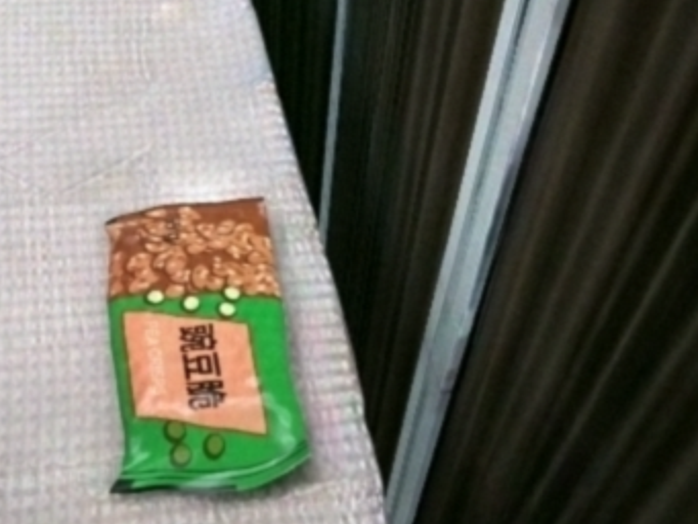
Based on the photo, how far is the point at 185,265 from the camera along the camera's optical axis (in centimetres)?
61.3

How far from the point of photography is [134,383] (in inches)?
22.13

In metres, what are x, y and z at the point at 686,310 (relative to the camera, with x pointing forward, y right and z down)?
(0.462, 0.158, 0.022)

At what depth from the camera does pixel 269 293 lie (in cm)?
61.0

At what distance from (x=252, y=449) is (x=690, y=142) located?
279 millimetres

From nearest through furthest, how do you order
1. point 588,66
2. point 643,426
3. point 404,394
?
point 588,66 → point 643,426 → point 404,394

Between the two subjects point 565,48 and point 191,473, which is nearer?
point 565,48

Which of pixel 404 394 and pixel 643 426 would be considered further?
pixel 404 394

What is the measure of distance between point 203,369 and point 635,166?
258mm

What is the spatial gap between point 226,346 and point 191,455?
6.7 centimetres

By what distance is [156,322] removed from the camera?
58.5cm

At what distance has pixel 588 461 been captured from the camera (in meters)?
0.59

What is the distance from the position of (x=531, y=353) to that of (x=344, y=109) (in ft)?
1.87

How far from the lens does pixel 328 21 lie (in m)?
1.14

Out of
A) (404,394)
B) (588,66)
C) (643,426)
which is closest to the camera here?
(588,66)

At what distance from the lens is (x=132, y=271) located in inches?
24.00

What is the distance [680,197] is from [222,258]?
0.941 feet

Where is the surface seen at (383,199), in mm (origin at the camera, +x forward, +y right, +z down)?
(852, 29, -52)

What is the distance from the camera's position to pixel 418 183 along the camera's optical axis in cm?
73.9

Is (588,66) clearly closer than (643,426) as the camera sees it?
Yes

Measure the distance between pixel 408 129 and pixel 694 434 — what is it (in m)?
0.34

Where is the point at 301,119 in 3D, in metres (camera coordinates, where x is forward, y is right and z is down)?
(1.281, -0.057, -0.175)

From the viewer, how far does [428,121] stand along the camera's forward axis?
2.305ft
